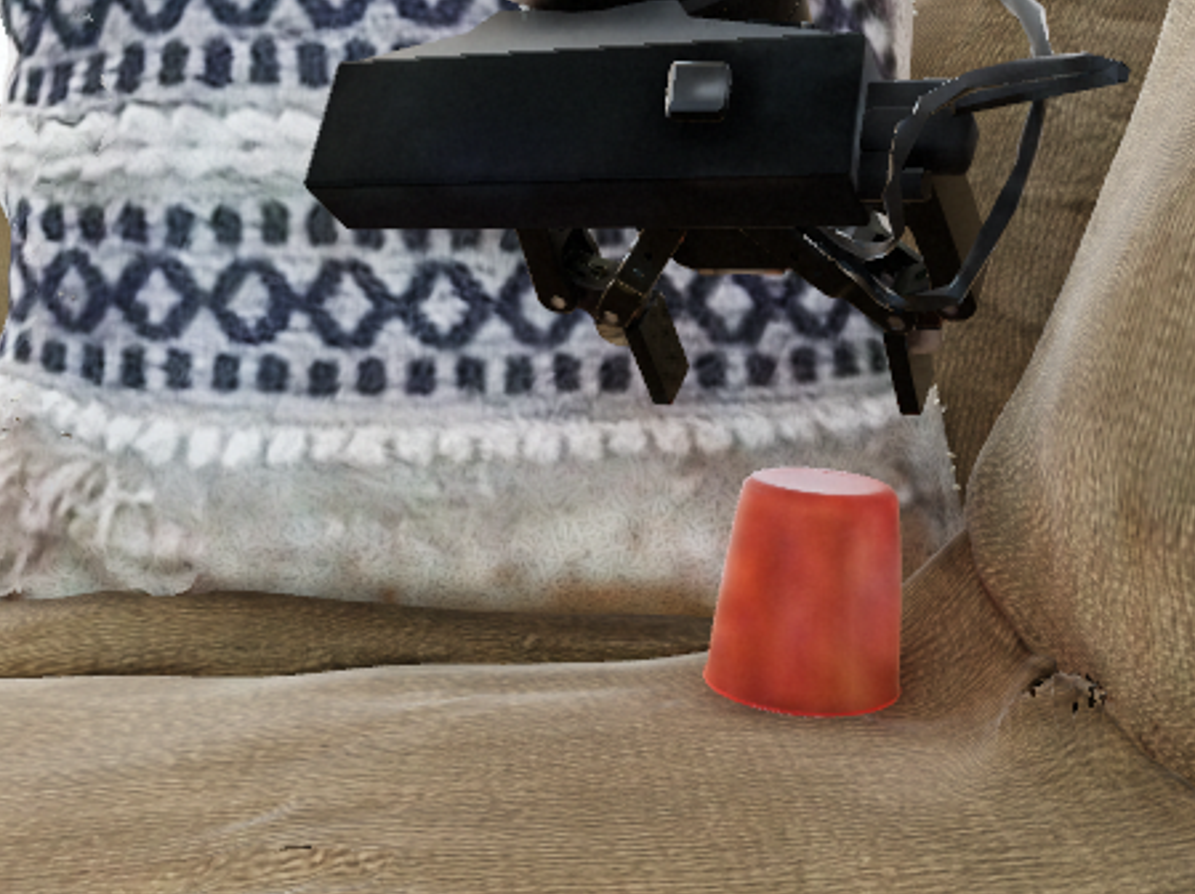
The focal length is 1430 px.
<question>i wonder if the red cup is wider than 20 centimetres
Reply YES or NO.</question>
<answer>NO.</answer>
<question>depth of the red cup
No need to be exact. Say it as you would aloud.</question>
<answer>Fifty-two centimetres.</answer>
